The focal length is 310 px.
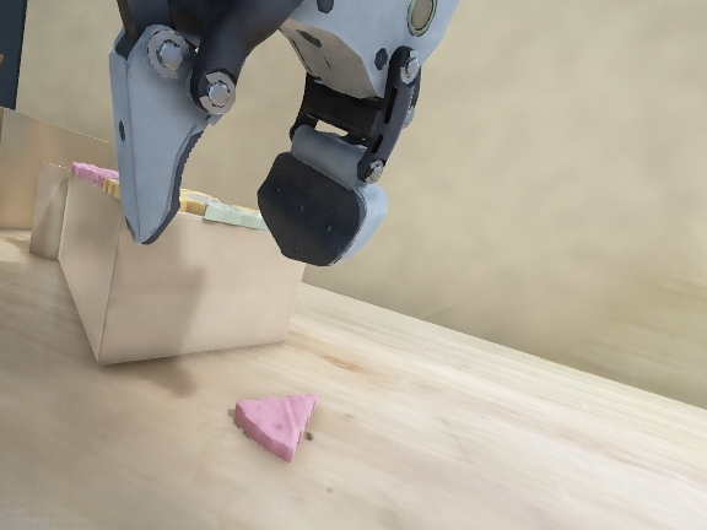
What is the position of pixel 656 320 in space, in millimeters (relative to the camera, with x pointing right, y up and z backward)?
(376, -70, -454)

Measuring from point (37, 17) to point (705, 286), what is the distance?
1.112 m

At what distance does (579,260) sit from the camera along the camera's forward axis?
0.455m

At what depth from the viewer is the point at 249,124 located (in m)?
0.482

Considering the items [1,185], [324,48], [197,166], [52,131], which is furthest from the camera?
[197,166]

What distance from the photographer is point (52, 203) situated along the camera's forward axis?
0.853 ft

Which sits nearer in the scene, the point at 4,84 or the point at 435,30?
the point at 435,30

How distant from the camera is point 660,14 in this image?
0.423 meters

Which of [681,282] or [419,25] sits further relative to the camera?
[681,282]

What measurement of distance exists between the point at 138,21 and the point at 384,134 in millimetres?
73

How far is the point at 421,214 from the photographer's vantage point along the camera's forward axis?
46.9cm

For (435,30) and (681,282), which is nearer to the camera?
(435,30)

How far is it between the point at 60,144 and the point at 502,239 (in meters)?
0.588

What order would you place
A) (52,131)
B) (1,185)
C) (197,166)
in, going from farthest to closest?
(197,166), (52,131), (1,185)

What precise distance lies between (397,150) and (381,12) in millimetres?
394

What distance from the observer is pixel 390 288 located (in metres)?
0.483

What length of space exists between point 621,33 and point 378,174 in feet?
1.659

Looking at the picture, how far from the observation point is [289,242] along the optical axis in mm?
136

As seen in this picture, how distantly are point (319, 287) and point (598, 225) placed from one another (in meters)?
0.379

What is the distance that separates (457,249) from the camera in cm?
46.9

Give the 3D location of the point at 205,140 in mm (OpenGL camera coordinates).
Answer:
(-248, 207, -491)

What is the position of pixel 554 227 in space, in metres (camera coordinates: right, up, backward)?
(0.259, 0.050, -0.455)

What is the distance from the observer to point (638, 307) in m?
0.454
